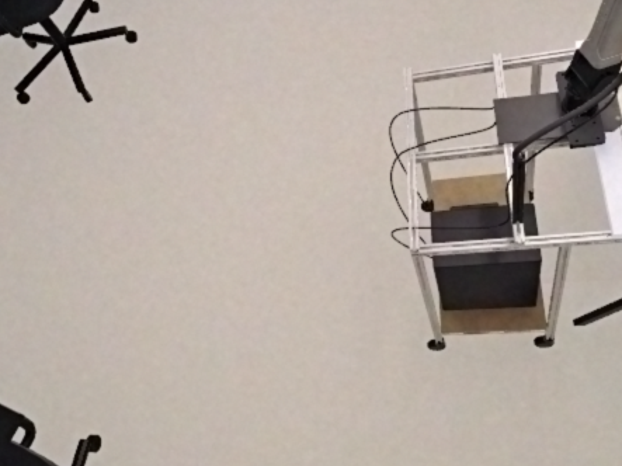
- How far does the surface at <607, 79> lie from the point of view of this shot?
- 1.30 m
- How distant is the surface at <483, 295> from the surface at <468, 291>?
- 0.05 m
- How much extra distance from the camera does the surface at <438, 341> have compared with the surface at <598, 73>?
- 0.64 m
